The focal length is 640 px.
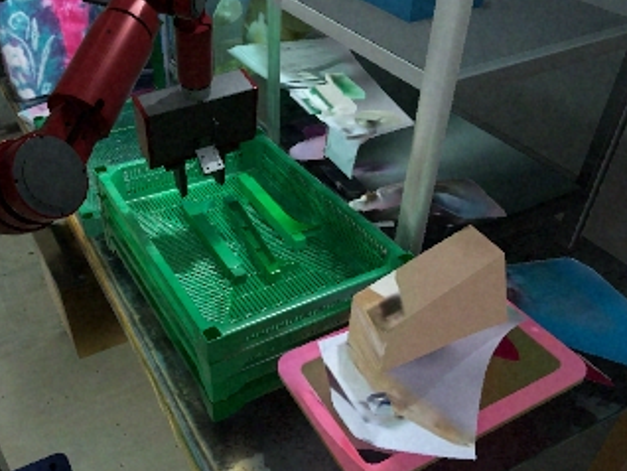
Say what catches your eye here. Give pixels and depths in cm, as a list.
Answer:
- blue pointed sheet (574, 294): 89.7 cm
- bright green bar (271, 213): 96.0 cm
- brown cardboard box (458, 270): 72.3 cm
- white paper sheets (432, 422): 66.3 cm
- green tray (227, 334): 70.6 cm

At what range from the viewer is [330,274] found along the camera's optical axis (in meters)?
0.883

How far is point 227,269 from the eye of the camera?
33.64 inches

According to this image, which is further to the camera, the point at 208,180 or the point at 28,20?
the point at 28,20

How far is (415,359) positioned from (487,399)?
0.192m

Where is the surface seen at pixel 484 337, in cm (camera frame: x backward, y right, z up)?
(-76.6, 19.7, -12.0)

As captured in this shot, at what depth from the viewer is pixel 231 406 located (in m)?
0.781

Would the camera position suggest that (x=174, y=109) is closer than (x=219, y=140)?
Yes

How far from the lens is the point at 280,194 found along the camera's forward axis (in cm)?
104.4

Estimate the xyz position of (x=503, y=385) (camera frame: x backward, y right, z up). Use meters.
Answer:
(-0.865, 0.248, -0.198)

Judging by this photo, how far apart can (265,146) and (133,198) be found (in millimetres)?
241

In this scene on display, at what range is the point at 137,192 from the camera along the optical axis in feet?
3.289

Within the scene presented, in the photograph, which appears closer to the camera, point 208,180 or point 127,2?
point 127,2

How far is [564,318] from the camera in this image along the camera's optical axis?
87.4 centimetres

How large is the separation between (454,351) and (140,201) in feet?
1.760

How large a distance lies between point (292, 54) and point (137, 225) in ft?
1.715

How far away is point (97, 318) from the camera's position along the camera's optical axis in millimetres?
1874

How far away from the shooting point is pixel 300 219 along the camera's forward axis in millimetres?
987
